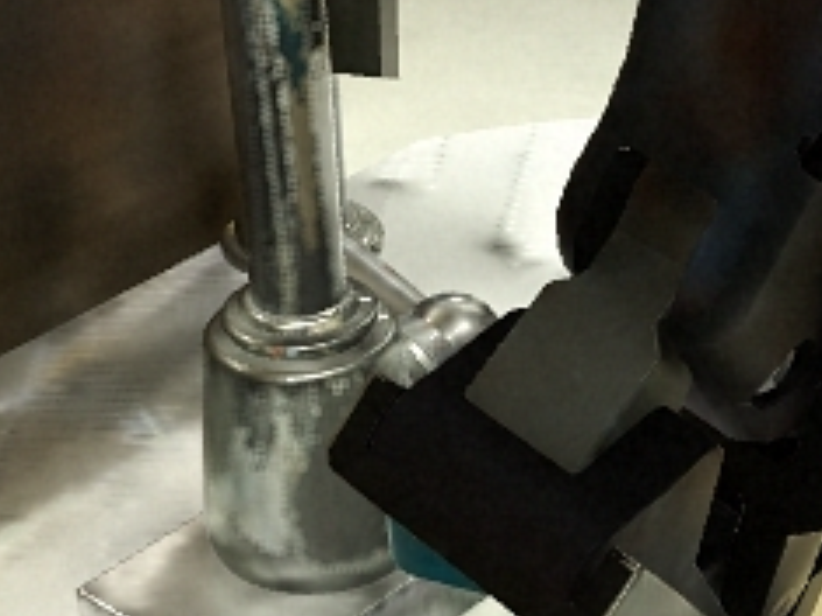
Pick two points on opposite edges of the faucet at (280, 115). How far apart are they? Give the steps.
True size ≈ 1.8 cm
Opposite edges: (231, 119), (331, 111)
Apparent size = sqrt((331 - 231)^2 + (119 - 111)^2) = 100 px
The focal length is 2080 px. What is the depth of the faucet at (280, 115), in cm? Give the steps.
Depth = focal length * true size / apparent size = 2080 * 1.8 / 100 = 37.4 cm
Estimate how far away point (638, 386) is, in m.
0.182
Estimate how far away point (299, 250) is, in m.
0.385
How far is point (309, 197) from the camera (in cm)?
38.0
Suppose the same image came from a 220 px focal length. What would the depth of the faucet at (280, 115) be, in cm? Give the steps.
Depth = focal length * true size / apparent size = 220 * 1.8 / 100 = 4.0 cm
